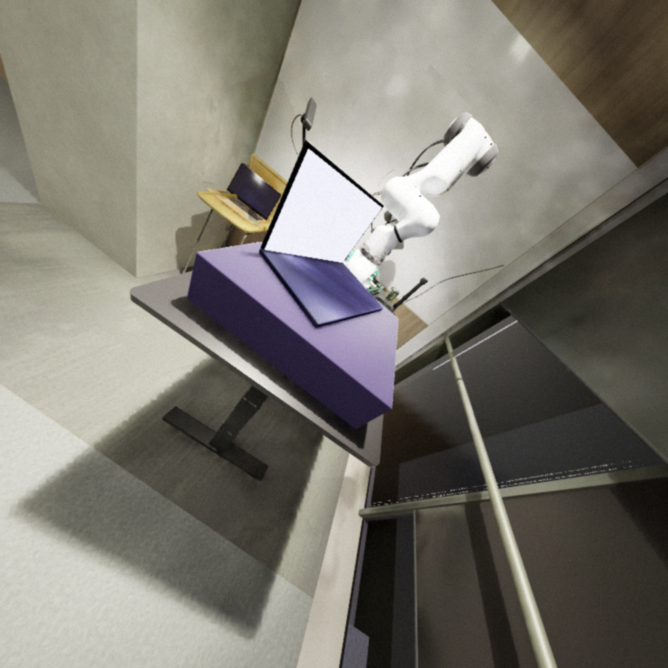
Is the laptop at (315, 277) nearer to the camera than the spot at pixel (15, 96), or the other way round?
The laptop at (315, 277)
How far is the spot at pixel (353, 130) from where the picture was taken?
Approximately 1220mm
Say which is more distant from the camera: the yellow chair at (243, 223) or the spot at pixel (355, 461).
The spot at pixel (355, 461)
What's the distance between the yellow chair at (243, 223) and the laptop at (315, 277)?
Approximately 991mm
